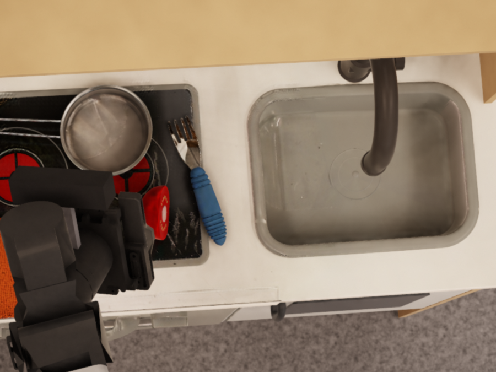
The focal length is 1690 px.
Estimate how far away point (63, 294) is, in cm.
145.7
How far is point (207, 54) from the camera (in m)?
1.38
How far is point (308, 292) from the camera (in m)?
1.80
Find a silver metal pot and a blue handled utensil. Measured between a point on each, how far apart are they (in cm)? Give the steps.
Silver metal pot: at (120, 118), depth ~ 180.1 cm
Blue handled utensil: at (213, 212), depth ~ 178.6 cm
Gap across the image ~ 14.1 cm
Depth gap = 180.1 - 178.6 = 1.5 cm
Distance = sqrt(gap across the image**2 + depth gap**2) = sqrt(14.1**2 + 1.5**2) = 14.2 cm
